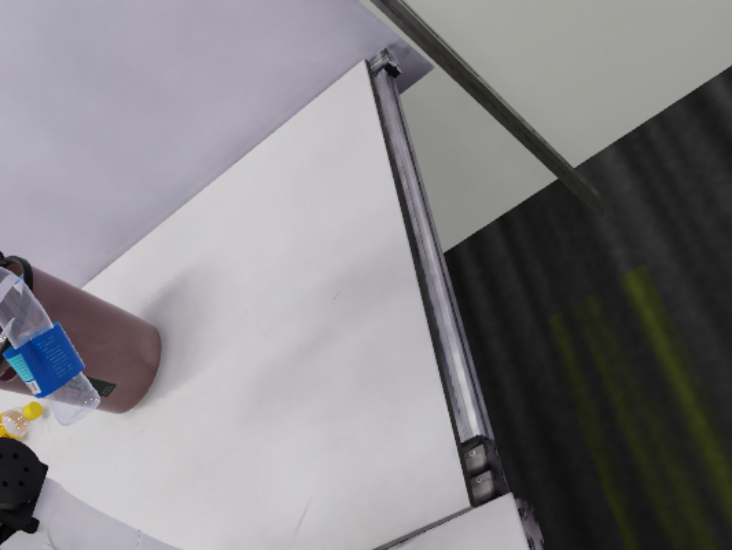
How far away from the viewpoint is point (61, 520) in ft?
2.307

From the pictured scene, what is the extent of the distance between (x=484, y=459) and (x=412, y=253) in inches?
11.26

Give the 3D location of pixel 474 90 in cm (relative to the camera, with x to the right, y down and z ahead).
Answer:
(19.0, -32.3, 138.7)

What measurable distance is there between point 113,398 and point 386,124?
1.954 feet

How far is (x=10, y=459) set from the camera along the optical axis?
26.80 inches

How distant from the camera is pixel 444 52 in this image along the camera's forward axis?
4.268 feet

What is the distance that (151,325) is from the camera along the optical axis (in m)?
1.307

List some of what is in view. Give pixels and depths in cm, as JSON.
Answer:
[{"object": "clear plastic bottle", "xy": [59, 377], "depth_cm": 93.7}]

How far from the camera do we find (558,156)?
1.566 m

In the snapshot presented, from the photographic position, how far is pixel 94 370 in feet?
3.897

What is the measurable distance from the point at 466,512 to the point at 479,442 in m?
0.074

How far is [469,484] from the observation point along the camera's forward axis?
83.2 centimetres

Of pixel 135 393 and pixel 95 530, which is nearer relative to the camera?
pixel 95 530

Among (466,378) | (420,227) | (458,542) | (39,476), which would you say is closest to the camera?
(39,476)

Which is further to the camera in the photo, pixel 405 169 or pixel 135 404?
pixel 135 404

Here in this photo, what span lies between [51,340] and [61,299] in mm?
238

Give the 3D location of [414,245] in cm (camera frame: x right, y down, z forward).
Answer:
(6.2, -3.8, 102.0)

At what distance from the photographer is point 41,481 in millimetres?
691
